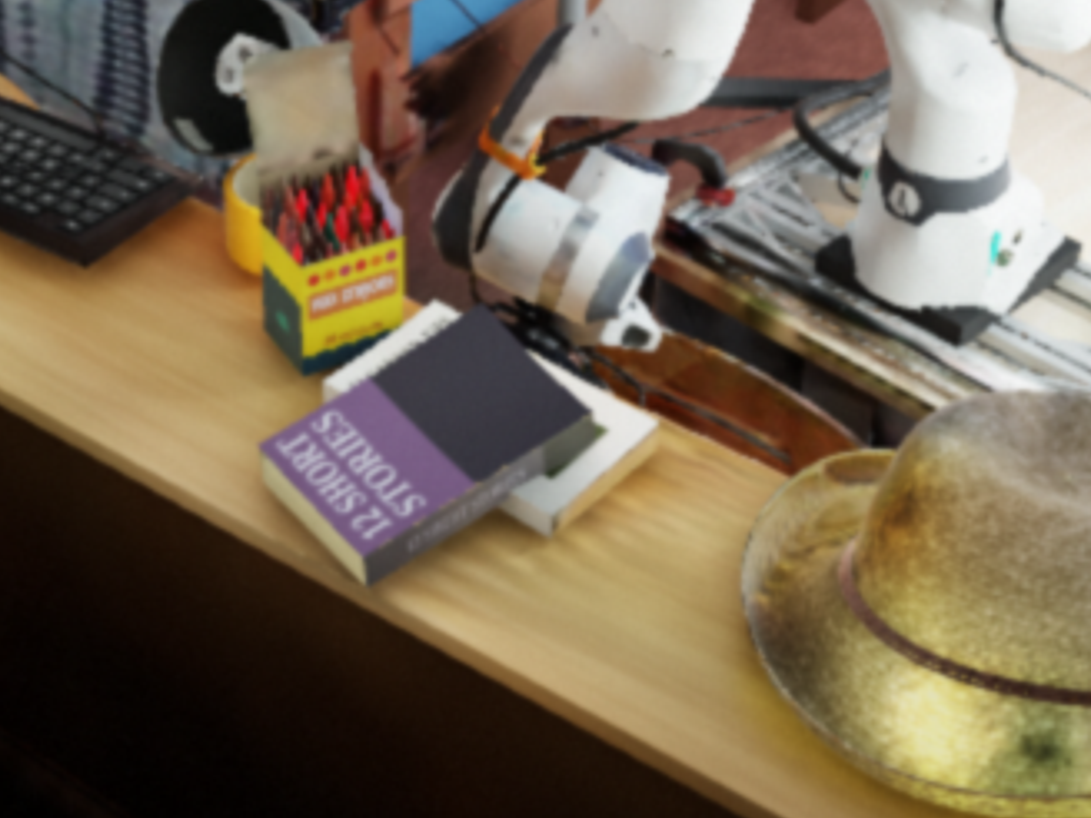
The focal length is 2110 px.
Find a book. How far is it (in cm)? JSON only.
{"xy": [573, 487], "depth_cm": 121.4}
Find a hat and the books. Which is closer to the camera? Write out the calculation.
Hat: at (1006, 533), depth: about 104.4 cm
Books: at (374, 470), depth: about 120.3 cm
Depths: 104.4 < 120.3
Answer: hat
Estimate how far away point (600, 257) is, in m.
1.75
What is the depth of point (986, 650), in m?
1.05
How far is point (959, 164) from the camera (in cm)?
191.6
